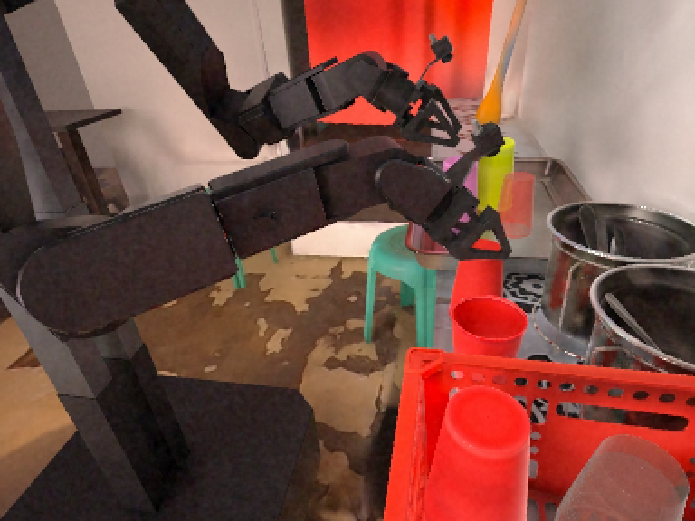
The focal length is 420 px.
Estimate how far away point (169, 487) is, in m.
0.944
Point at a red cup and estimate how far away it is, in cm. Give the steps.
Pixel: (485, 458)
Endpoints: (434, 453), (529, 453)
Size in the image = 529 − 434 = 95 px
Physical size ≈ 6.0 cm
Depth = focal length × physical size ÷ size in the image = 420 × 6.0 ÷ 95 = 26.5 cm
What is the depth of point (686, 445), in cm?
30.8
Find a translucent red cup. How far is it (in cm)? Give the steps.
Pixel: (516, 207)
Endpoints: (513, 238), (516, 172)
Size in the image = √((516 − 513)² + (238 − 172)²) = 66 px
Physical size ≈ 12.0 cm
Depth = focal length × physical size ÷ size in the image = 420 × 12.0 ÷ 66 = 76.4 cm
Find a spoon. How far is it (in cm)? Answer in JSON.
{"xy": [592, 236], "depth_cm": 54.2}
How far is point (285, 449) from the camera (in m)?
1.006
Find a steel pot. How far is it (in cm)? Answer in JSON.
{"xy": [572, 293], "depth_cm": 48.9}
